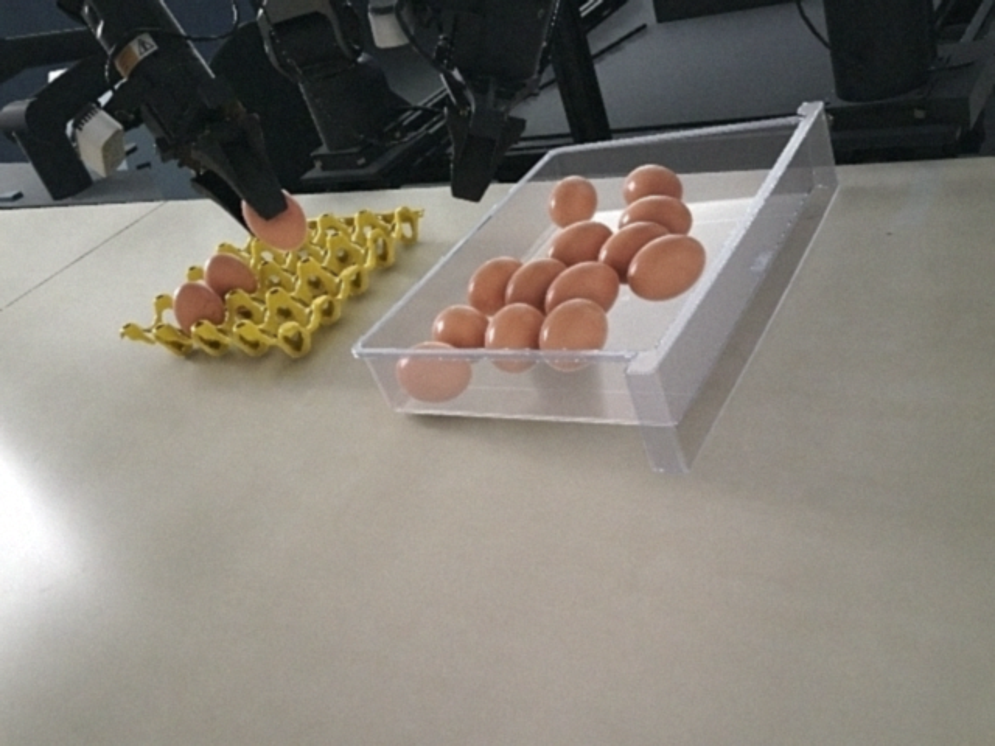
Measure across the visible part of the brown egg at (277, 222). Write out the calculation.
Real size ≈ 4.2 cm
Edge pixels: (251, 229), (304, 215)
Size in the image = √((304 - 251)² + (229 - 215)²) = 55 px
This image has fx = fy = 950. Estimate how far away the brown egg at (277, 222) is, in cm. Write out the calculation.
Depth = focal length × real size / size in the image = 950 × 4.2 / 55 = 72.5 cm
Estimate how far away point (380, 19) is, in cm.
58.7
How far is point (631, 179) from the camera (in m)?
0.775
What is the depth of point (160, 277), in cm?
107.0
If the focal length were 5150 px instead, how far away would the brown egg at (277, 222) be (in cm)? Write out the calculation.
Depth = focal length × real size / size in the image = 5150 × 4.2 / 55 = 393.3 cm
